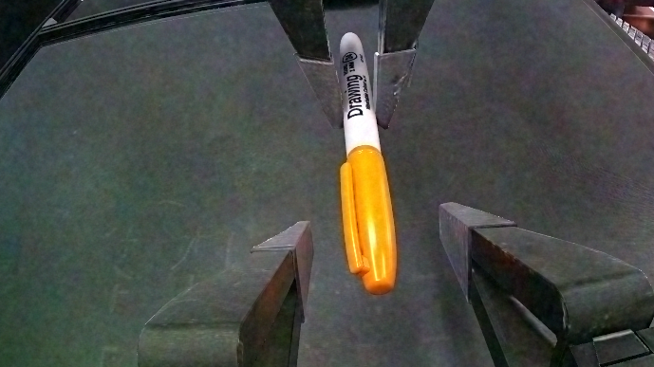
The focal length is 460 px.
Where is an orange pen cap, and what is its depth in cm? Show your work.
Position in the image: (357, 190)
Edges: (343, 224), (393, 219)
Apparent span = √((393 - 343)² + (224 - 219)²) = 50 px
Actual span ≈ 1.5 cm
Distance = focal length × actual span / apparent span = 460 × 1.5 / 50 = 13.8 cm
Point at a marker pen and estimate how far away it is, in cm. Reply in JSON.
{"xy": [350, 82], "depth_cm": 18.0}
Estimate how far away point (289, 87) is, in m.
0.39
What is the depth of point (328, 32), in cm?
45.7
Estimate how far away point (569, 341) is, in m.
0.07
